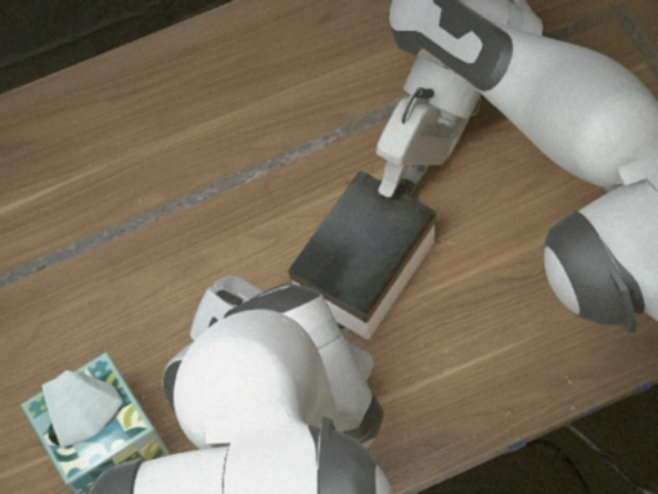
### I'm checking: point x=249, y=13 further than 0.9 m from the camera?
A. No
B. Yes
B

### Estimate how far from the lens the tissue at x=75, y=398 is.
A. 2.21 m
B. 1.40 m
B

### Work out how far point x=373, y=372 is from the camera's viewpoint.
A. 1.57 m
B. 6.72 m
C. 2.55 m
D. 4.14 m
A

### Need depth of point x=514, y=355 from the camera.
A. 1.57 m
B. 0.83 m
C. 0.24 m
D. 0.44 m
A

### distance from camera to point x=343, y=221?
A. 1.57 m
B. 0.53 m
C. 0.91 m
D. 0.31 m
A

